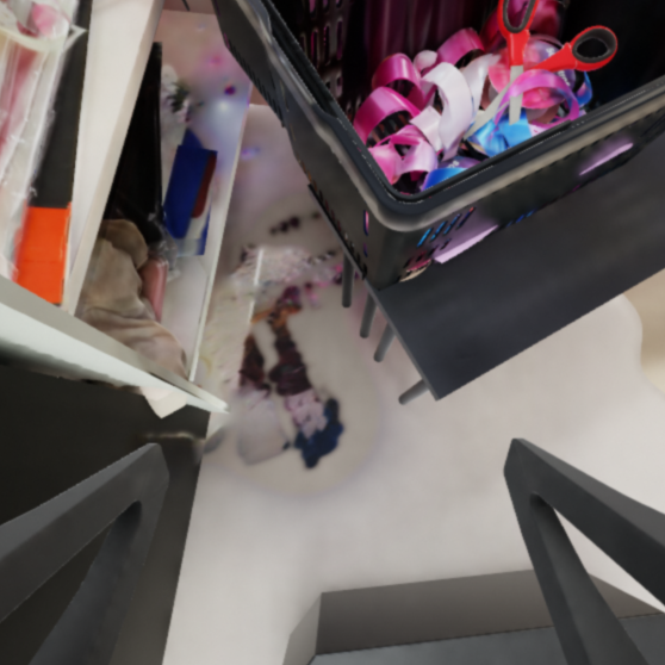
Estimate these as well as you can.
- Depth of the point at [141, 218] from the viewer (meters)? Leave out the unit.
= 0.601
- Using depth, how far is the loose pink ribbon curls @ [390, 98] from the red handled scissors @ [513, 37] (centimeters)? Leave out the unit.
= 15.8
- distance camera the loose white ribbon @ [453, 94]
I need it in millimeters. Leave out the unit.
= 409
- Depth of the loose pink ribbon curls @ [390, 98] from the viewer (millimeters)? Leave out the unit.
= 431
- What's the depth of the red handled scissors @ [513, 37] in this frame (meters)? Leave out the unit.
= 0.426
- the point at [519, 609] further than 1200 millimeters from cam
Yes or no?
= No.
